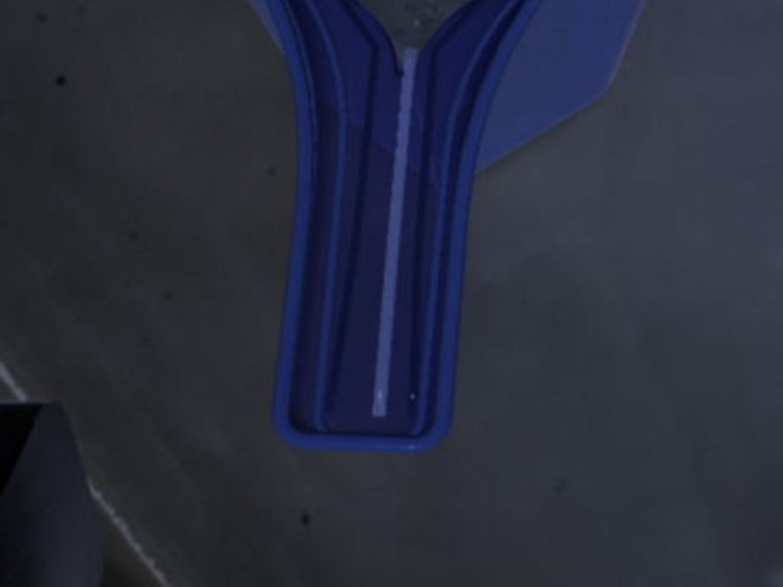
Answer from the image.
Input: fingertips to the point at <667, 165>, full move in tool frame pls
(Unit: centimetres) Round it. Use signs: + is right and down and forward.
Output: 3, 1, 8
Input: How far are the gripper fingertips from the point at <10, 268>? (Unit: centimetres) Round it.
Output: 10
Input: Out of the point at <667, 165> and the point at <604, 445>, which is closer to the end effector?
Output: point at <604, 445>
